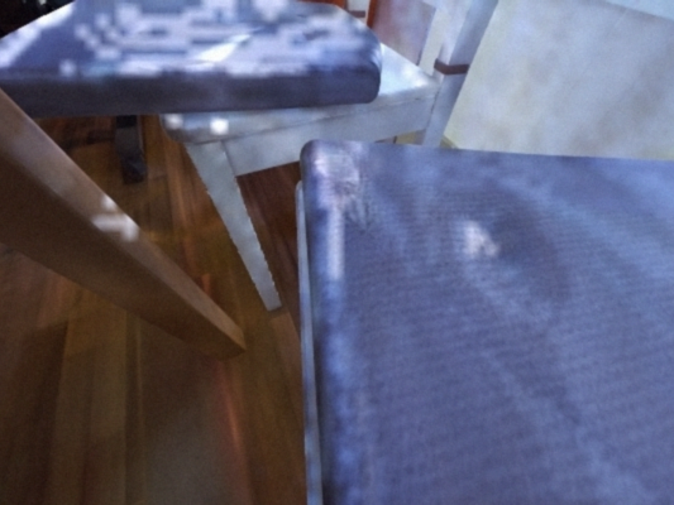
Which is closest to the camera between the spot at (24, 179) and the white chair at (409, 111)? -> the spot at (24, 179)
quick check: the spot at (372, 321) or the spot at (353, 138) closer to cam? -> the spot at (372, 321)
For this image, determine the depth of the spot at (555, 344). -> about 3.7 in
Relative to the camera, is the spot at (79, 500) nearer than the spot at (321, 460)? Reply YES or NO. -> NO
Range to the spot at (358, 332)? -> about 3.9 in
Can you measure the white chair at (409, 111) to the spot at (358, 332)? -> about 15.8 in
